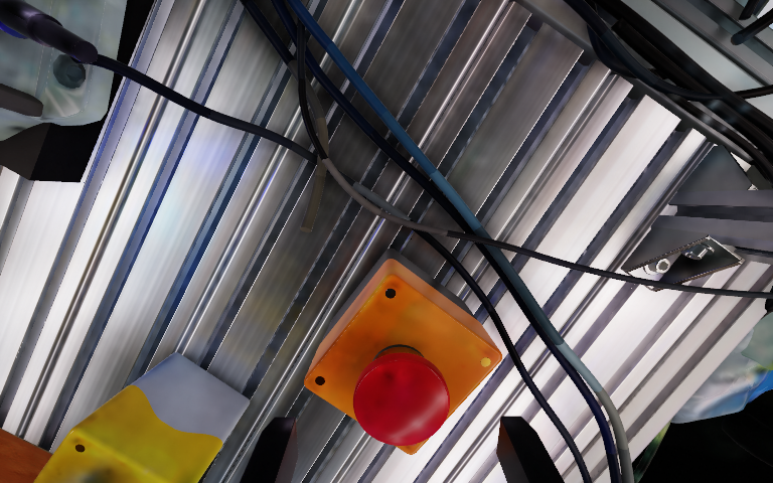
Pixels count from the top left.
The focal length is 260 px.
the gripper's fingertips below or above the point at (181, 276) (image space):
below
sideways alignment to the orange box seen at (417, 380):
0.9 cm to the right
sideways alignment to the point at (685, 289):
18.6 cm to the right
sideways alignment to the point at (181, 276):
15.7 cm to the left
